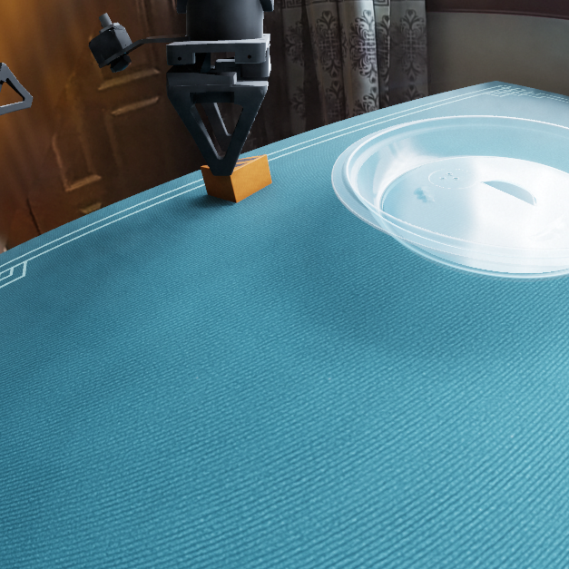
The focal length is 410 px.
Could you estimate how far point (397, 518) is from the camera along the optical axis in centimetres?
11.8

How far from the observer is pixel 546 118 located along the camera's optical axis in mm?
388

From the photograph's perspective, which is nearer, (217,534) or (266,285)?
(217,534)

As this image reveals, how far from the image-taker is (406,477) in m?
0.130

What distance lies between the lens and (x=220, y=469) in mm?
146

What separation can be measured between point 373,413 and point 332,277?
0.303 feet

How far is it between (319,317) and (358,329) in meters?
0.022

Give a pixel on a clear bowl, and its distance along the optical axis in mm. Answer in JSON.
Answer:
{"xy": [544, 180], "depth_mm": 263}

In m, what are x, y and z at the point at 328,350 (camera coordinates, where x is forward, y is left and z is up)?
(0.186, -0.020, -0.030)

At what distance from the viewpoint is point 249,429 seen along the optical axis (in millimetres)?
159

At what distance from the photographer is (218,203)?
33.3 centimetres

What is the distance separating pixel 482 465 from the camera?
0.125 metres

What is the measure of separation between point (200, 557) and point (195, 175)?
13.79 inches

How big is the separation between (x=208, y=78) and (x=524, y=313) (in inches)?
9.07

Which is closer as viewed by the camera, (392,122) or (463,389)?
(463,389)

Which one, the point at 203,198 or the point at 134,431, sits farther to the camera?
the point at 203,198

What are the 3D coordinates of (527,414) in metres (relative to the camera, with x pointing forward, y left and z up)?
(0.135, -0.093, -0.053)

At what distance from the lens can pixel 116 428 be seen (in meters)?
0.168
